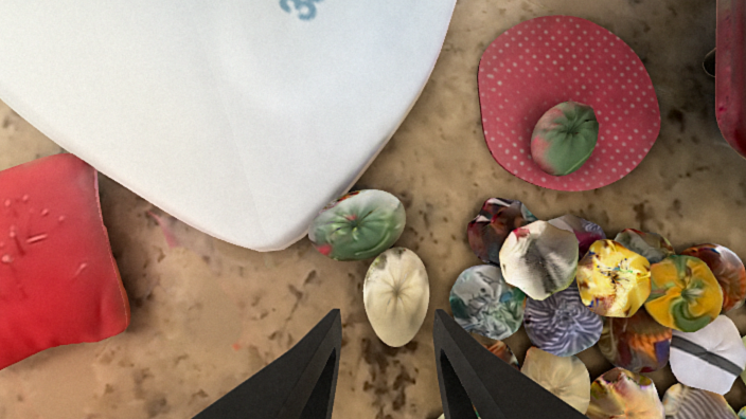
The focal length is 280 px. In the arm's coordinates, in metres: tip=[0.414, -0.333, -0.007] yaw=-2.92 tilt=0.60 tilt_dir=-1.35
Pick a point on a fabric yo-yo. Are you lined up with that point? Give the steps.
Fabric yo-yo: pixel (386, 275)
Spot straight below the gripper: (387, 318)
Gap right in the picture ≈ -0.001 m
Gap up in the picture ≈ 0.018 m
Picture right, in the arm's axes = (cos(yaw), sin(yaw)) = (cos(-2.92), sin(-2.92)) = (-0.976, -0.220)
Picture up, in the arm's axes = (-sin(yaw), cos(yaw)) = (0.220, -0.976)
Move = gap right × picture right + gap up × picture up = -0.001 × (-0.976, -0.220) + 0.018 × (0.220, -0.976) = (0.005, -0.017) m
Target = tip + move = (0.414, -0.333) + (0.005, -0.017) = (0.419, -0.350) m
Length of the move = √(0.005² + (-0.017)²) = 0.018 m
Lined up (within 0.02 m)? 0.018 < 0.02, so yes
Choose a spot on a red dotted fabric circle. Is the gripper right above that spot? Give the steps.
Red dotted fabric circle: pixel (536, 51)
Spot straight below the gripper: (387, 318)
Gap right in the picture ≈ 0.083 m
Gap up in the picture ≈ 0.142 m
Picture right, in the arm's axes = (cos(yaw), sin(yaw)) = (cos(-2.92), sin(-2.92)) = (-0.976, -0.220)
Picture up, in the arm's axes = (-sin(yaw), cos(yaw)) = (0.220, -0.976)
Move = gap right × picture right + gap up × picture up = 0.083 × (-0.976, -0.220) + 0.142 × (0.220, -0.976) = (-0.050, -0.157) m
Target = tip + move = (0.414, -0.333) + (-0.050, -0.157) = (0.364, -0.490) m
Length of the move = √((-0.050)² + (-0.157)²) = 0.165 m
Lined up (within 0.02 m)? 0.165 ≥ 0.02, so no
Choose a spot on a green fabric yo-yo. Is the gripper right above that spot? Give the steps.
Green fabric yo-yo: pixel (574, 130)
Spot straight below the gripper: (387, 318)
Gap right in the picture ≈ 0.092 m
Gap up in the picture ≈ 0.089 m
Picture right, in the arm's axes = (cos(yaw), sin(yaw)) = (cos(-2.92), sin(-2.92)) = (-0.976, -0.220)
Picture up, in the arm's axes = (-sin(yaw), cos(yaw)) = (0.220, -0.976)
Move = gap right × picture right + gap up × picture up = 0.092 × (-0.976, -0.220) + 0.089 × (0.220, -0.976) = (-0.070, -0.107) m
Target = tip + move = (0.414, -0.333) + (-0.070, -0.107) = (0.344, -0.440) m
Length of the move = √((-0.070)² + (-0.107)²) = 0.128 m
Lined up (within 0.02 m)? 0.128 ≥ 0.02, so no
